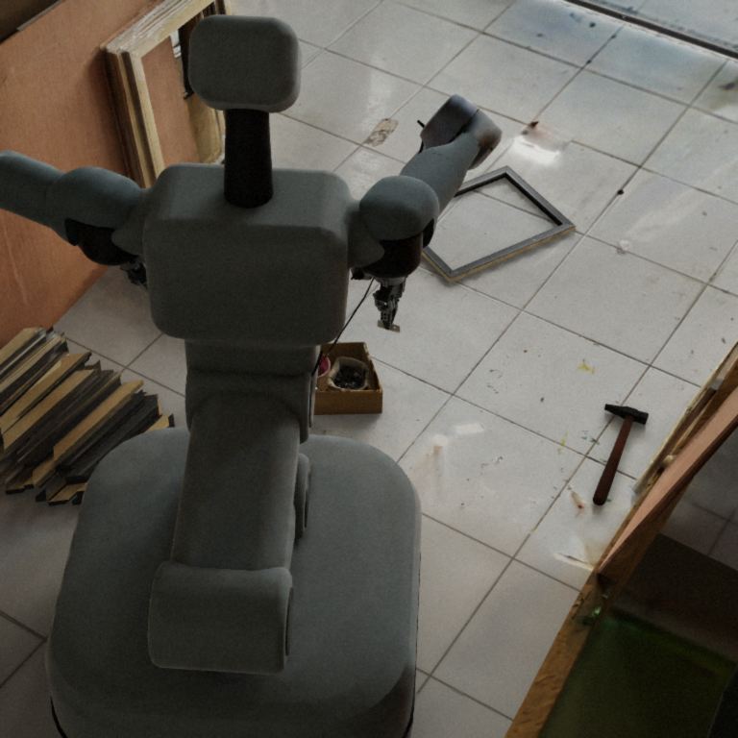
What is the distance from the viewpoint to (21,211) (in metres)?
2.29

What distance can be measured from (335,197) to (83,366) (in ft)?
3.26

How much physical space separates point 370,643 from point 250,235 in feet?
2.15

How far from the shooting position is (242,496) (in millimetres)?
2236

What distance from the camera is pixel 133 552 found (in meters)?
2.40

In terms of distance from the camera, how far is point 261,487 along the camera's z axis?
224.6 centimetres

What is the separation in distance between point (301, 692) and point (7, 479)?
2.838 ft

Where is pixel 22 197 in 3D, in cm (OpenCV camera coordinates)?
(-52.7, -26.1, 227.4)

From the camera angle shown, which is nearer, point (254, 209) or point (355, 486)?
point (254, 209)

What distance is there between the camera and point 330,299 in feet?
7.25

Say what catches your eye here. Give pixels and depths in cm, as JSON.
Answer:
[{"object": "beige frame strip", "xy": [40, 412], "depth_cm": 287.6}, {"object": "frame moulding", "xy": [111, 429], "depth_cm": 288.0}, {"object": "reddish-brown wooden board", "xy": [713, 432], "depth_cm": 233.6}]

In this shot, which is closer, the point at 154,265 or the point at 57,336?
the point at 154,265

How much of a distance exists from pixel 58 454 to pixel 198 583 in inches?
30.48

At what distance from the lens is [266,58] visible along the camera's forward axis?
2.01 meters

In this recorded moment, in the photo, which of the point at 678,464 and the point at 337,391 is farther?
the point at 337,391

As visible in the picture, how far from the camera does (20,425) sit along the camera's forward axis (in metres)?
2.85

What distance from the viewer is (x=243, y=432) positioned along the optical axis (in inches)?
90.72

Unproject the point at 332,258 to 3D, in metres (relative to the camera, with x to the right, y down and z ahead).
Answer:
(-0.053, -0.160, 2.156)
